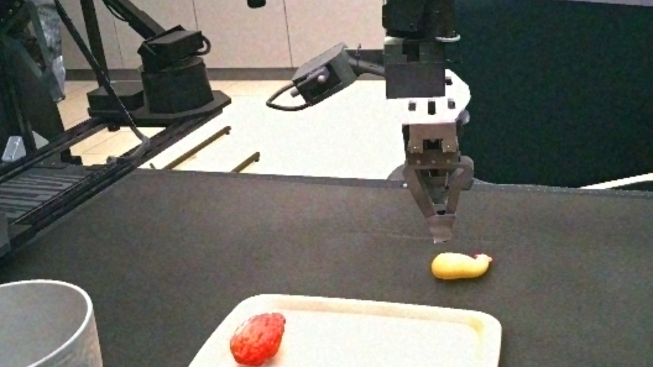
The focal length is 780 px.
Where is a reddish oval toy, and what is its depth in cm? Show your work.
Position in the image: (261, 346)
Edges: (246, 320), (273, 356)
Size in the image = sqrt((273 - 246)^2 + (356 - 320)^2) = 45 px
Actual size ≈ 3.4 cm
Distance from the camera = focal length * actual size / size in the image = 780 * 3.4 / 45 = 58.9 cm
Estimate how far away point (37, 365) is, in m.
0.429
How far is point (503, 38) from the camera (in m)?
1.259
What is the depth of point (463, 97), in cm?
61.3
